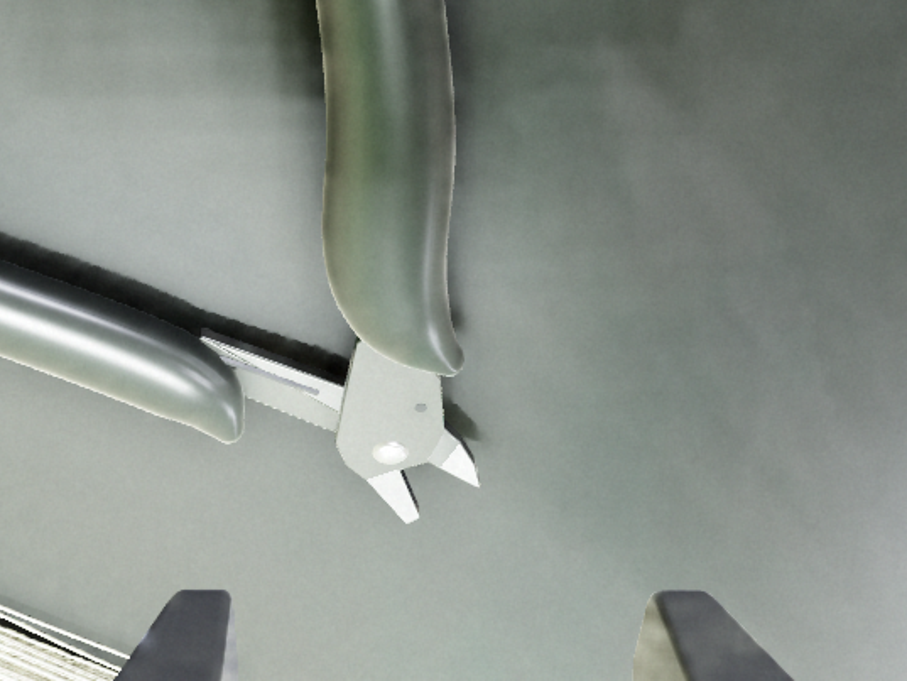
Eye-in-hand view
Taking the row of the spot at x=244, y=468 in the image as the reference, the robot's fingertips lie below it.
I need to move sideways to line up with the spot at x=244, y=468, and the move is 0.02 m to the left.
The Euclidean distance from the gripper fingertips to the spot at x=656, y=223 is 0.07 m.
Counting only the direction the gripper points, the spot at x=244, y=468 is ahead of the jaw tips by 0.07 m.
